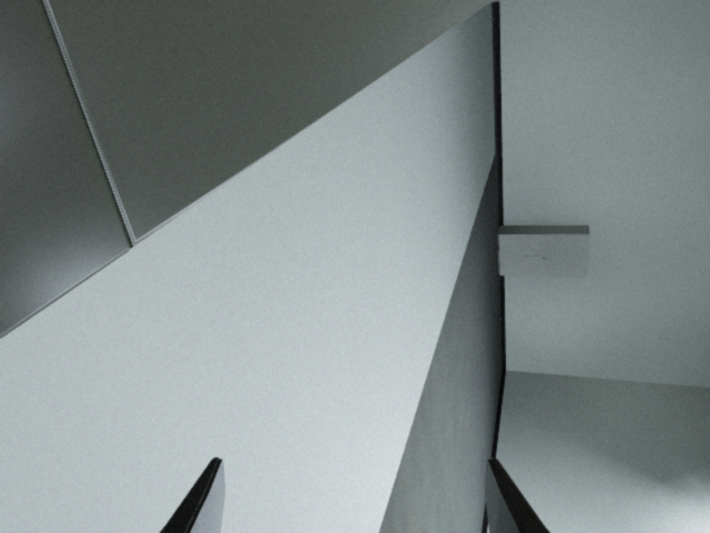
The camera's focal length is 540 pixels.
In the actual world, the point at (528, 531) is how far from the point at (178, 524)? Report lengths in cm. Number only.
8.1

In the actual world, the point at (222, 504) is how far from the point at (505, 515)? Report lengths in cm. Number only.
7.6

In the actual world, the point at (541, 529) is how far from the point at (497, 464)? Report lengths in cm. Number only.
2.4

